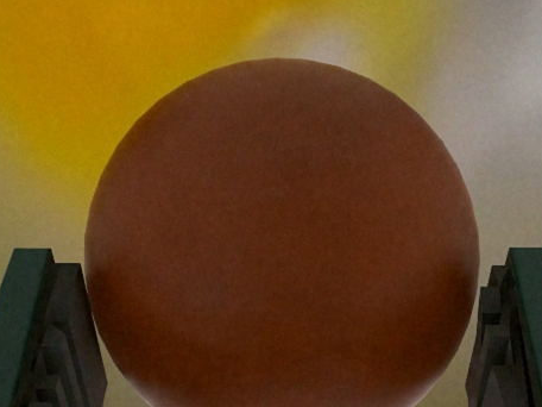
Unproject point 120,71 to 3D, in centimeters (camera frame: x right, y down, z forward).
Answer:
(-2.6, -2.2, 16.3)

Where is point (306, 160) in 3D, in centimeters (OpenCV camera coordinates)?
(0.4, -0.4, 9.7)

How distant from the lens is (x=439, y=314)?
10.1cm

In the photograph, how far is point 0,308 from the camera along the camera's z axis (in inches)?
3.89

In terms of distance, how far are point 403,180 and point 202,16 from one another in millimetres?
71

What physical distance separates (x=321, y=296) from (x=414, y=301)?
1.1 centimetres

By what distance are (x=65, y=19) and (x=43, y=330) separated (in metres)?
0.07

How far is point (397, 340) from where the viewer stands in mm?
98

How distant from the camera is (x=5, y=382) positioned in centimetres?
9.2

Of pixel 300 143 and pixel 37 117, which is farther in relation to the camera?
pixel 37 117

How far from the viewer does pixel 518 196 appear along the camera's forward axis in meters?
0.17

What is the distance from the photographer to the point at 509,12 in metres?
0.16

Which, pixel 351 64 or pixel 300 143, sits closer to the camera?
pixel 300 143

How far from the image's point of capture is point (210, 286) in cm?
9.5

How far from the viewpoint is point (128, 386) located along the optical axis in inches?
6.42

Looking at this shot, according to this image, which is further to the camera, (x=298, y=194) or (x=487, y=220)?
(x=487, y=220)
